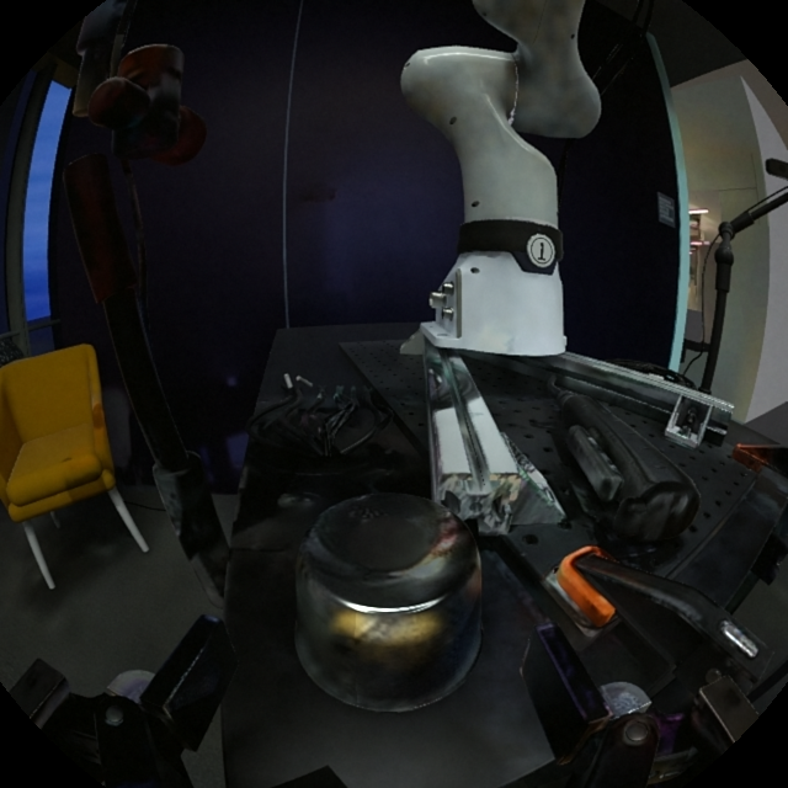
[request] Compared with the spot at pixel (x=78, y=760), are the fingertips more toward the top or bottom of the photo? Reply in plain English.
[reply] The fingertips are closer to the top edge than the spot at pixel (x=78, y=760).
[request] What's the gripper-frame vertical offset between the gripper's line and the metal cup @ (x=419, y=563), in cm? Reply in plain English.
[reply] Go 2.1 cm up.
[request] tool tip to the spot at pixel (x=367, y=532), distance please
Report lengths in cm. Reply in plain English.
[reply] Something like 3.2 cm.
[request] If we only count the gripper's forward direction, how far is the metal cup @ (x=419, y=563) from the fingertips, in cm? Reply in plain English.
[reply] Approx. 0.7 cm.
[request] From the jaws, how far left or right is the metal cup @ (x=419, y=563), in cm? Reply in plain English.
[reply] It comes to 1.2 cm to the right.
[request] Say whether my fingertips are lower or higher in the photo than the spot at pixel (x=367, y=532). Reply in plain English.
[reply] In the photo, the fingertips appear lower than the spot at pixel (x=367, y=532).
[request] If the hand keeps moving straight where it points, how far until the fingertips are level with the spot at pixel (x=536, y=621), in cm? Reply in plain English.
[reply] 2.9 cm in the pointing direction.
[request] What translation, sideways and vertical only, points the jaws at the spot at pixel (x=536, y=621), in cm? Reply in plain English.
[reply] 6.8 cm to the right and 3.2 cm down.
